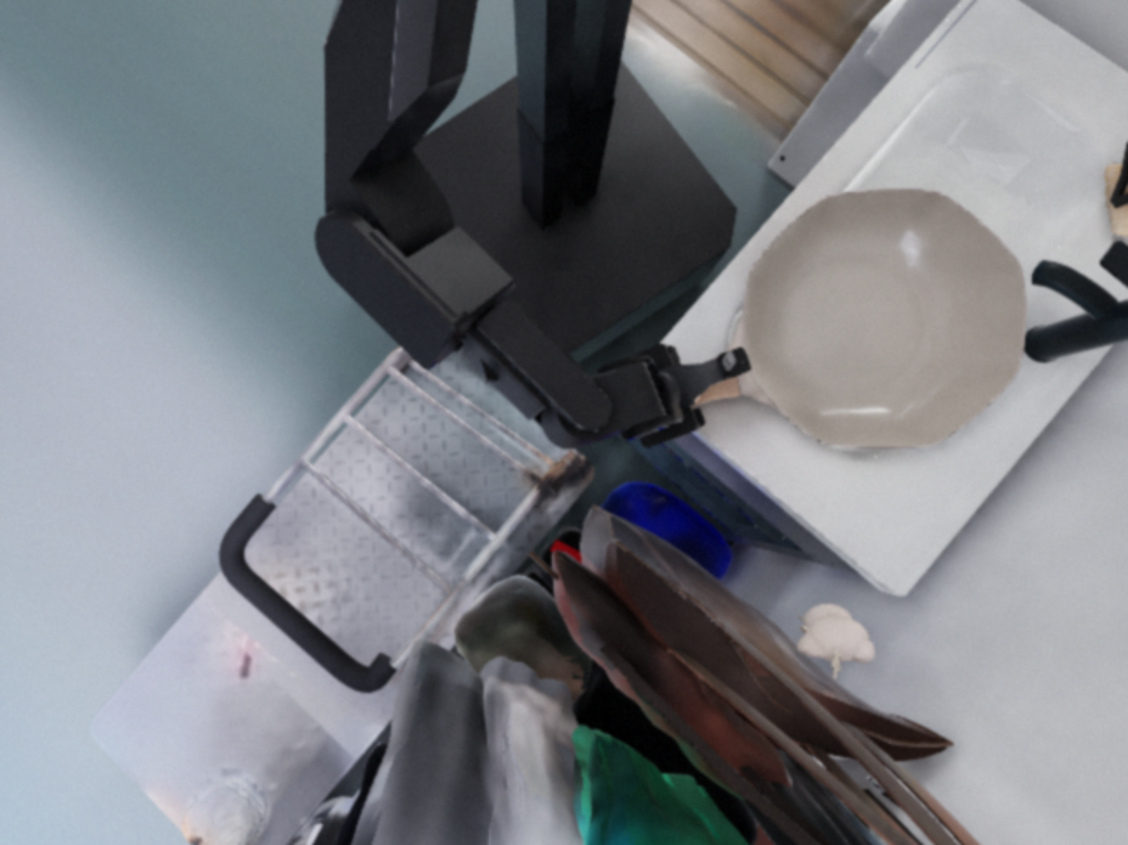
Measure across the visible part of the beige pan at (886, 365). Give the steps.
True size ≈ 31.3 cm
Opposite edges: (838, 446), (913, 188)
Size in pixels = √((913 − 838)² + (446 − 188)²) = 269 px
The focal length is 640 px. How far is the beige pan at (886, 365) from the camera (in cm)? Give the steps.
Distance = focal length × true size ÷ size in pixels = 640 × 31.3 ÷ 269 = 74.5 cm
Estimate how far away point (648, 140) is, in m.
1.416
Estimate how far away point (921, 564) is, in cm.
74.7
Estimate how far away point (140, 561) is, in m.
1.615
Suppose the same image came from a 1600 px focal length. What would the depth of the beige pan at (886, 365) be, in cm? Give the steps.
Distance = focal length × true size ÷ size in pixels = 1600 × 31.3 ÷ 269 = 186.2 cm
